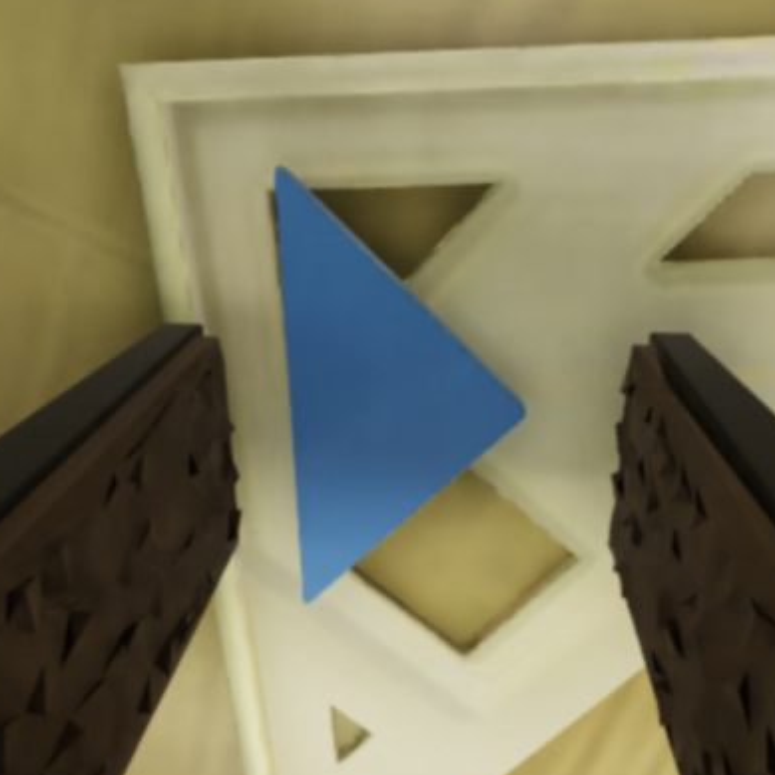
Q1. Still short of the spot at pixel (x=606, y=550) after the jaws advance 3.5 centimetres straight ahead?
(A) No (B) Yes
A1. A

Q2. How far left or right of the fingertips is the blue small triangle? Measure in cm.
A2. 0.9 centimetres to the left

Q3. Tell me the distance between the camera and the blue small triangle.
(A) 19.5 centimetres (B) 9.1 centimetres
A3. B

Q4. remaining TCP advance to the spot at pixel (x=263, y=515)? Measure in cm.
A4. 1.5 centimetres

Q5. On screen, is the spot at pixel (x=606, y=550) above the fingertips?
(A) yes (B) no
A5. B

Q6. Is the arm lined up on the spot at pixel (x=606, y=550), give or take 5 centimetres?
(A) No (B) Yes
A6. B

